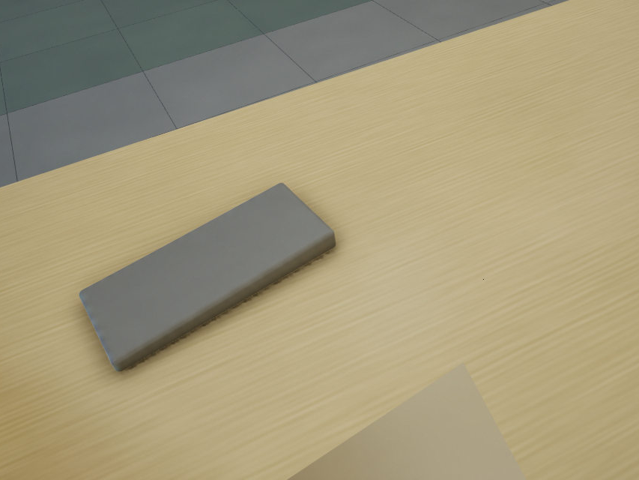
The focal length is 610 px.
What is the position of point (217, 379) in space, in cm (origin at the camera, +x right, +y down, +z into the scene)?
(-3.4, 4.7, 20.6)

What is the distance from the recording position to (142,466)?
0.186 metres

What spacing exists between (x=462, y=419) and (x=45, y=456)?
0.131 m

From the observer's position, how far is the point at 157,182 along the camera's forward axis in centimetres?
29.7

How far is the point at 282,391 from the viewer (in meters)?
0.199

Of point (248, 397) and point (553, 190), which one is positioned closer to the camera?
point (248, 397)

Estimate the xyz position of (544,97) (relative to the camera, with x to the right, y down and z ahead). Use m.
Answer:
(0.115, -0.073, 0.305)

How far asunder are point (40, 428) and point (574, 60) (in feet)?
1.016

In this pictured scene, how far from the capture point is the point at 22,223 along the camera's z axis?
0.287 m

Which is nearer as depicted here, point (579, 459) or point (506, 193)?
point (579, 459)

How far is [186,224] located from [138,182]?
1.83 inches

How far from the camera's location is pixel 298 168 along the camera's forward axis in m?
0.290

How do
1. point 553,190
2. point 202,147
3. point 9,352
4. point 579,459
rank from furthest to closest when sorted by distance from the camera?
point 202,147 → point 553,190 → point 9,352 → point 579,459

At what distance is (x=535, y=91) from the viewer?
311 millimetres

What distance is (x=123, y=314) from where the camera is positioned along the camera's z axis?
22.5 cm

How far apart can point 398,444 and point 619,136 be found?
18.4 centimetres

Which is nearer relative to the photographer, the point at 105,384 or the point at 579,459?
the point at 579,459

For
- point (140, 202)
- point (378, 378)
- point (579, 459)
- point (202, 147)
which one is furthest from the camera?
point (202, 147)

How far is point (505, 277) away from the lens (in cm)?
22.1

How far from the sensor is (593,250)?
0.224 meters

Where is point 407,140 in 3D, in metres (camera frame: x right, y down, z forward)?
(0.043, -0.049, 0.294)

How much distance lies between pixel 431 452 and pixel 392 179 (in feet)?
0.435

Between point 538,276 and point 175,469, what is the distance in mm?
140
